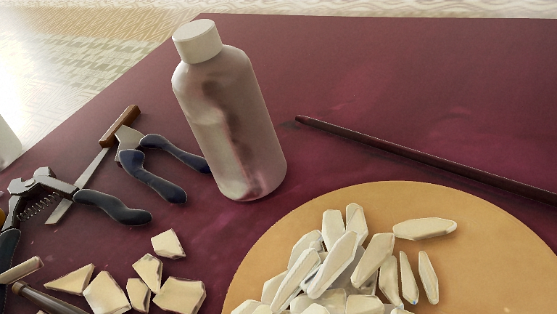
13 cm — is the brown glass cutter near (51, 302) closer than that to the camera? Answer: nope
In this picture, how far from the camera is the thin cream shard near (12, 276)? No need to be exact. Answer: 36 cm
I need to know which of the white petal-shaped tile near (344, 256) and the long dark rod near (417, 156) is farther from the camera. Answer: the long dark rod
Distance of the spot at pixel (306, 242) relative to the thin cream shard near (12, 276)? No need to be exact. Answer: 24 cm
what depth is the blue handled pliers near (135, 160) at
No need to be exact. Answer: 44 cm
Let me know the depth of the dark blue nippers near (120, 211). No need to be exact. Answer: 39 cm
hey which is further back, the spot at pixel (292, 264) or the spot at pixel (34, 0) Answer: the spot at pixel (34, 0)
